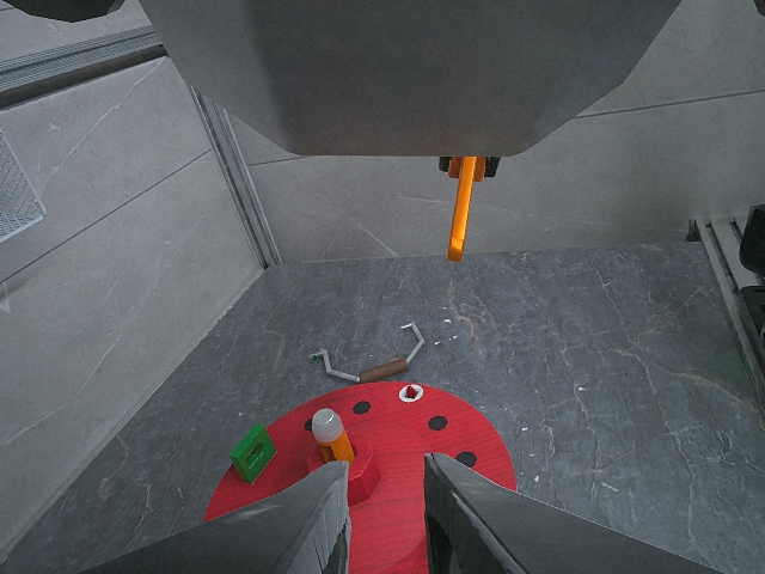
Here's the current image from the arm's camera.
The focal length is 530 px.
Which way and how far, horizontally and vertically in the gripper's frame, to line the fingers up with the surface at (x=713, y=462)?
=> right 279 mm, then down 165 mm
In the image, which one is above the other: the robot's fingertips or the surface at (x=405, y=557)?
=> the robot's fingertips
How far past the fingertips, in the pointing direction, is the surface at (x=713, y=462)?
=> approximately 304 mm
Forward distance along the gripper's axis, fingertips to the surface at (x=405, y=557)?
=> approximately 101 mm
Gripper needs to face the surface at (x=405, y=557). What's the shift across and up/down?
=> right 9 mm, then down 96 mm
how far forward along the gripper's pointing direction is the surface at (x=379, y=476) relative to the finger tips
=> approximately 133 mm
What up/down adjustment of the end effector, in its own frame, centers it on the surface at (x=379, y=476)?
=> down 76 mm
